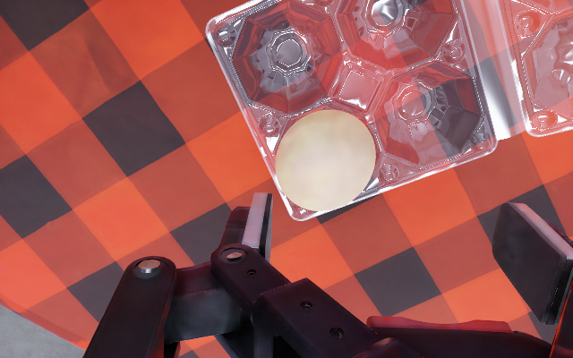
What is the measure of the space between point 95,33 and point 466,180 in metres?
0.212

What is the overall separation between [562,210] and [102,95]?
0.264m

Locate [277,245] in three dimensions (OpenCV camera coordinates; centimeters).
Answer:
(-0.6, 4.0, 27.4)

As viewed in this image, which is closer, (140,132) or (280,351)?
(280,351)

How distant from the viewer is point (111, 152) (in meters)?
0.253

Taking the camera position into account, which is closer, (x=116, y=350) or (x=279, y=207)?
(x=116, y=350)

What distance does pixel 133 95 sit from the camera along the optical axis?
24.0 cm

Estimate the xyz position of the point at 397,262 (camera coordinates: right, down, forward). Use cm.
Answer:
(6.8, 5.1, 27.7)

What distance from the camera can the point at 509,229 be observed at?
14.9 cm

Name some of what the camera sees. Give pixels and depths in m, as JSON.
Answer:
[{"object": "egg", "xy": [315, 177], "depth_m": 0.183}]

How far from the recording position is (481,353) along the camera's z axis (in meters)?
0.088

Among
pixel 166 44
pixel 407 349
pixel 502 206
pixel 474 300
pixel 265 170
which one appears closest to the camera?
pixel 407 349

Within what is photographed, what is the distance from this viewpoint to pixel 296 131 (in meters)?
0.200

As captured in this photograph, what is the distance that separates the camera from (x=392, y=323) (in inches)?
3.77

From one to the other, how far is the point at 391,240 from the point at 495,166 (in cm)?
7.1

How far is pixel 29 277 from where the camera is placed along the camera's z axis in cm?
28.7

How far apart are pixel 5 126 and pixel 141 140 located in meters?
0.073

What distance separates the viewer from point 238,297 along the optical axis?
4.02 inches
